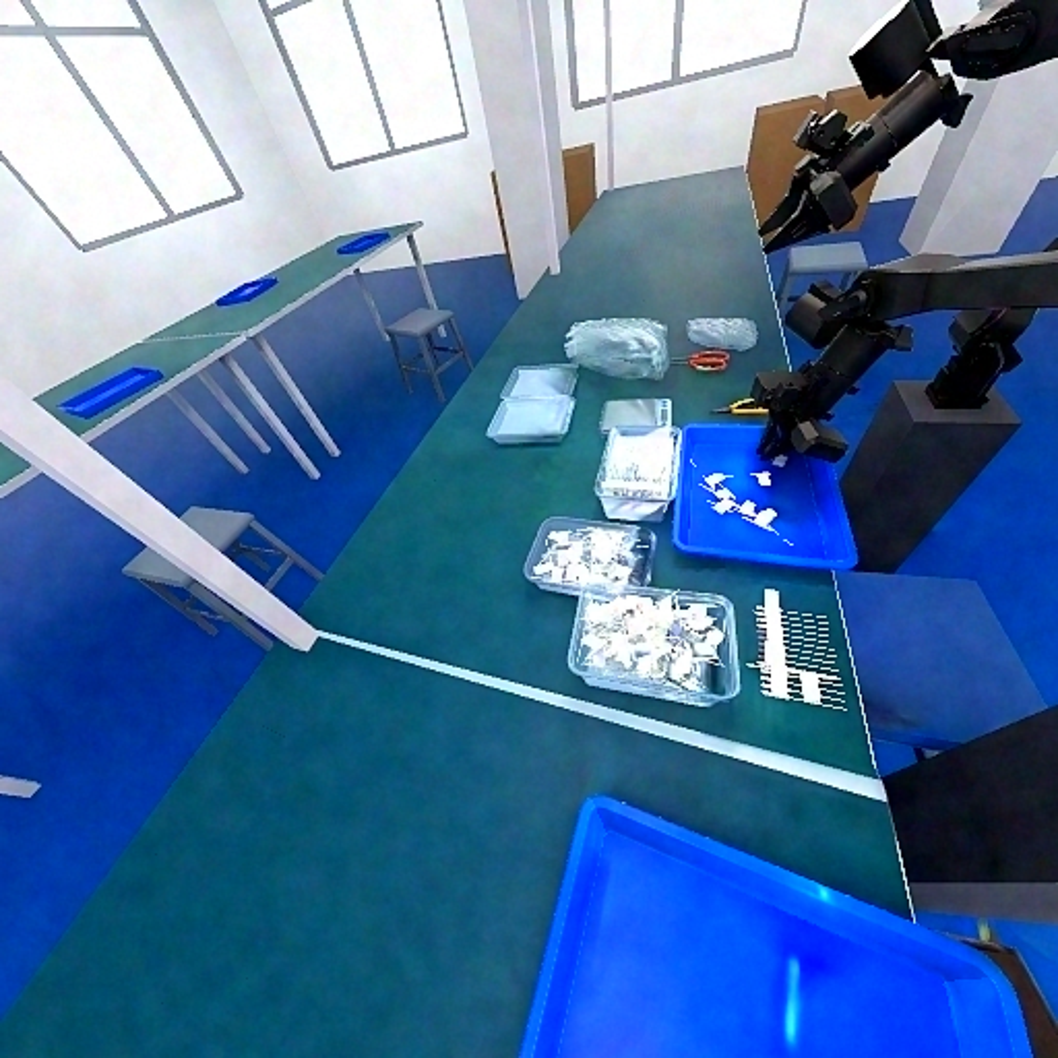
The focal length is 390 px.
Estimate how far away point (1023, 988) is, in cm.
41.1
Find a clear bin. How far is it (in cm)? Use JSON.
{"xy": [627, 511], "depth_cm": 63.1}
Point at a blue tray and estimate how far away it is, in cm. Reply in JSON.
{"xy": [817, 540], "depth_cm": 56.0}
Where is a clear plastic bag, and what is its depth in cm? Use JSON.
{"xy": [631, 354], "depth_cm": 84.8}
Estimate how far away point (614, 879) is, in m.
0.37
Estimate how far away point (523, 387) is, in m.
0.96
